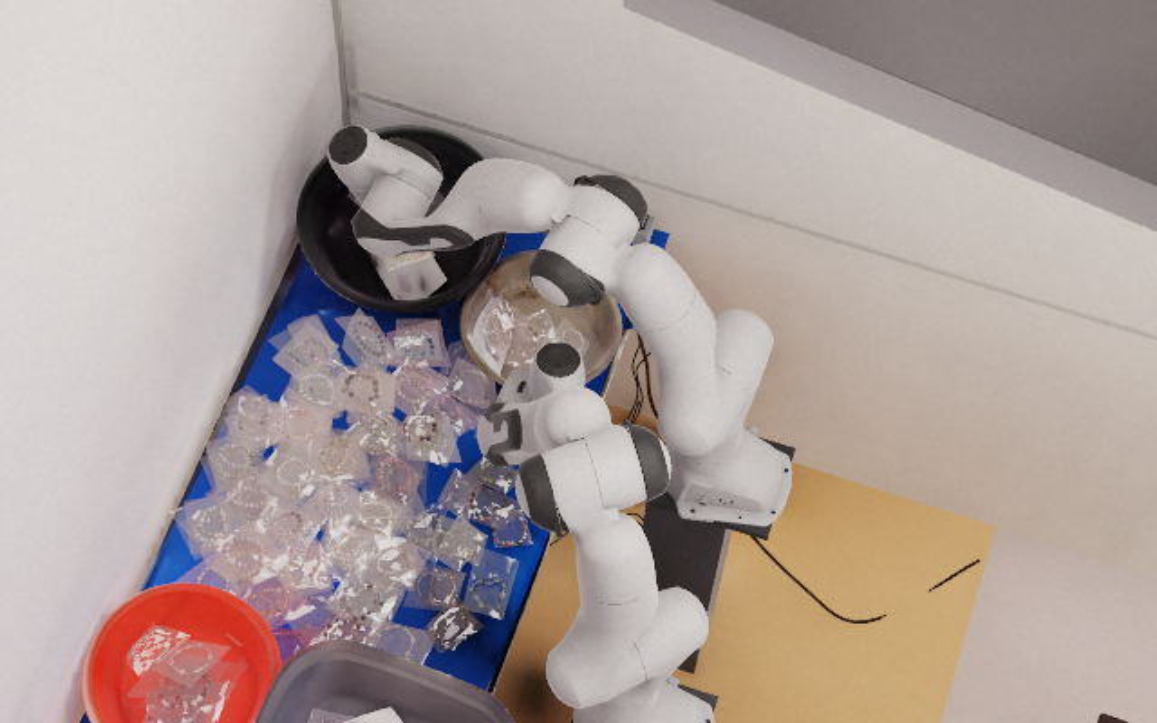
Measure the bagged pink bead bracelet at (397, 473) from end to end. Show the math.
True span ≈ 8.9 cm
Endpoints: (369, 463), (419, 482)
Span in the image = √((419 − 369)² + (482 − 463)²) = 53 px
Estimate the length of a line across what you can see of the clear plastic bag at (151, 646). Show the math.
True span ≈ 9.3 cm
Endpoints: (128, 665), (175, 629)
Span in the image = √((175 − 128)² + (665 − 629)²) = 59 px
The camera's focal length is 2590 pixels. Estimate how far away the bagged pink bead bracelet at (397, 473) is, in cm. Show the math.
Distance = focal length × true span ÷ span in the image = 2590 × 8.9 ÷ 53 = 434.9 cm
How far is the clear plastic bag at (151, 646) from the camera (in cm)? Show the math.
Distance = focal length × true span ÷ span in the image = 2590 × 9.3 ÷ 59 = 408.3 cm
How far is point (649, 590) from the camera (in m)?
3.67
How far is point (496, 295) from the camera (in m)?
4.42
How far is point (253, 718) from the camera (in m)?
4.05
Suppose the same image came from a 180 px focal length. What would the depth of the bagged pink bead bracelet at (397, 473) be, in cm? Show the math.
Distance = focal length × true span ÷ span in the image = 180 × 8.9 ÷ 53 = 30.2 cm
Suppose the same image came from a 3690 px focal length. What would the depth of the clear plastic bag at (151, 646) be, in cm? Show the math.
Distance = focal length × true span ÷ span in the image = 3690 × 9.3 ÷ 59 = 581.6 cm
